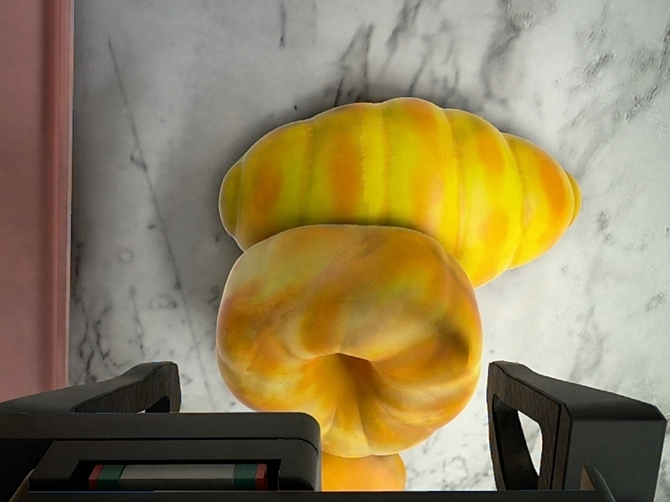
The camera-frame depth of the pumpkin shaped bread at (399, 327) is two hundred seventeen millimetres.
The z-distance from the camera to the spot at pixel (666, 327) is three hundred nine millimetres.
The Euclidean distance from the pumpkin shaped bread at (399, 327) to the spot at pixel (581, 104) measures one hundred twenty-one millimetres.
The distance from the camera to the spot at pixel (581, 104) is two hundred seventy-three millimetres.
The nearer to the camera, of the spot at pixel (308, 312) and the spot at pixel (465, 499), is the spot at pixel (465, 499).
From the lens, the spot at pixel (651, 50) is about two hundred seventy millimetres away.
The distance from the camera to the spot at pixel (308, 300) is two hundred thirteen millimetres.
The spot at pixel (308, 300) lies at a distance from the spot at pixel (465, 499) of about one hundred six millimetres.
